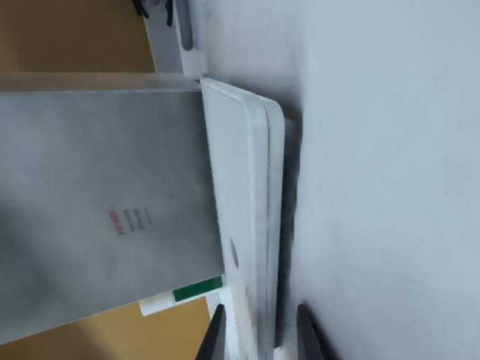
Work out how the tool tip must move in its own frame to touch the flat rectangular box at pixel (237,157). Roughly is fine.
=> The fingertips need to go 1 cm to the left, 8 cm up and 1 cm forward.
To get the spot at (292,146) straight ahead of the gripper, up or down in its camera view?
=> Looks like up.
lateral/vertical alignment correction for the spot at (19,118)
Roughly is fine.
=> Shift it 12 cm to the left and 8 cm up.
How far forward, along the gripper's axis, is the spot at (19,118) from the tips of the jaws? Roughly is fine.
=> Roughly 5 cm ahead of the tips.
